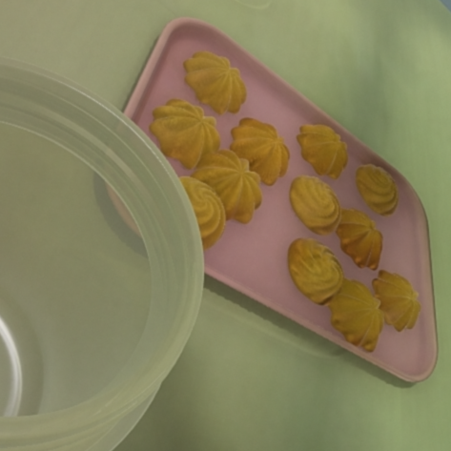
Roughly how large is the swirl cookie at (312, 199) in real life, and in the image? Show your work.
Physical size ~ 4.2 cm
Endpoints: (297, 176), (333, 231)
Size in the image = sqrt((333 - 297)**2 + (231 - 176)**2) = 66 px
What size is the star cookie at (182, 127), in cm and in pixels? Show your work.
Physical size ~ 3.6 cm
Endpoints: (165, 104), (203, 155)
Size in the image = sqrt((203 - 165)**2 + (155 - 104)**2) = 64 px
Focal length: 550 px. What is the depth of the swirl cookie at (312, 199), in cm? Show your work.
Depth = focal length * physical size / size in the image = 550 * 4.2 / 66 = 35.0 cm
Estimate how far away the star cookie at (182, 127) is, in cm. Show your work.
Depth = focal length * physical size / size in the image = 550 * 3.6 / 64 = 30.9 cm
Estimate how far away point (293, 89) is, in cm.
37.9
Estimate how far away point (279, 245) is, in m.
0.311
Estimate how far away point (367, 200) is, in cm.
39.0
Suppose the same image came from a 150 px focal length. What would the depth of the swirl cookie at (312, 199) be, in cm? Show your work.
Depth = focal length * physical size / size in the image = 150 * 4.2 / 66 = 9.5 cm
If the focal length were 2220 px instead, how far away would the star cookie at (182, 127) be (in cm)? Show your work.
Depth = focal length * physical size / size in the image = 2220 * 3.6 / 64 = 124.9 cm
